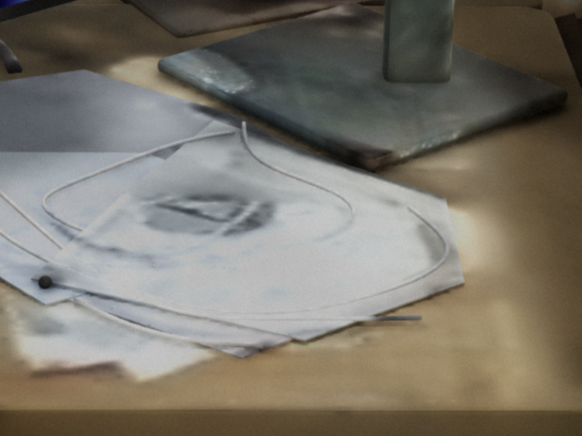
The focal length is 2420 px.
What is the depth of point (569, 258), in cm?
159.1
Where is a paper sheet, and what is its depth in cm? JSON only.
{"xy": [235, 234], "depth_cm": 159.4}
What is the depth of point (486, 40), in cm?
193.7
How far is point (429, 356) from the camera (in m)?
1.468
